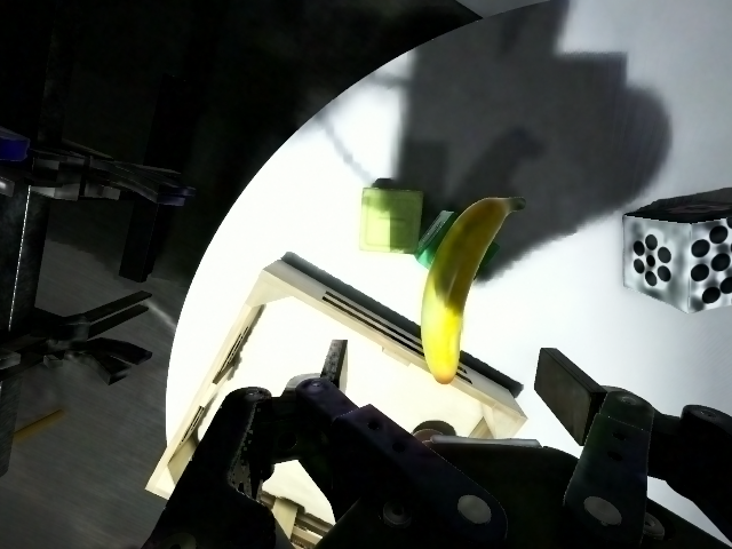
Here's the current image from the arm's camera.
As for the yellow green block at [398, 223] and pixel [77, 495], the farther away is pixel [77, 495].
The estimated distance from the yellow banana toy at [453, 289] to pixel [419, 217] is 7.1 cm.
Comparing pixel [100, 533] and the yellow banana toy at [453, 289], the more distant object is pixel [100, 533].
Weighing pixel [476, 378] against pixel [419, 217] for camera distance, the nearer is pixel [419, 217].
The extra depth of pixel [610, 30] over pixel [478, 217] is 4.3 cm.
